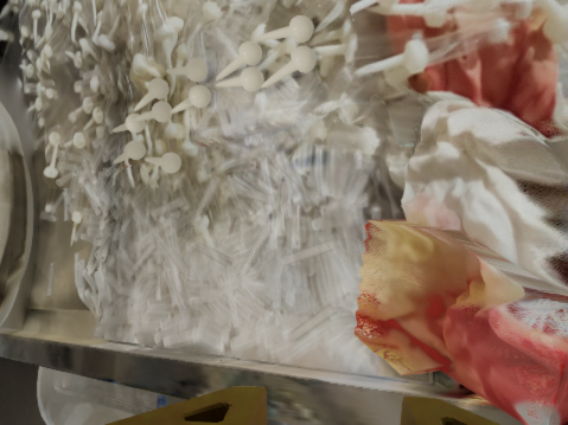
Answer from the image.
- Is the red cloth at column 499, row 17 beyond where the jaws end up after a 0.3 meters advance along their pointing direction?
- no
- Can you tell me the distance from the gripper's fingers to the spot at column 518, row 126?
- 0.203 meters
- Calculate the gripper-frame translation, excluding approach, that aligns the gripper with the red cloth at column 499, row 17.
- right: 0.073 meters / up: 0.033 meters
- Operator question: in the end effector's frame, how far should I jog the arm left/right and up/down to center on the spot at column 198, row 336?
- left: 0.102 meters / down: 0.209 meters
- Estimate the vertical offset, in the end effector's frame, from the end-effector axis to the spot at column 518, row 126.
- down: 0.011 meters
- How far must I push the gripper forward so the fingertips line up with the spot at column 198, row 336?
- 0.275 meters
